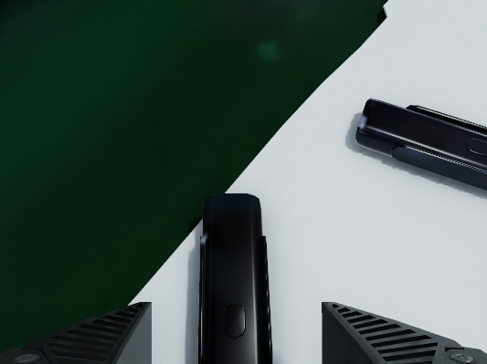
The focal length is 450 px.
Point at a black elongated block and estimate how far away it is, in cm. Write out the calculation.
Pixel: (239, 311)
Edge pixels: (199, 278), (268, 278)
Span in the image = 268 − 199 = 69 px
Real span ≈ 2.9 cm
Depth = focal length × real span / span in the image = 450 × 2.9 / 69 = 18.9 cm
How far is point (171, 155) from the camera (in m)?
0.250
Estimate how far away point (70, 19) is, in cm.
30.3
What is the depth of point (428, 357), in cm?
10.8
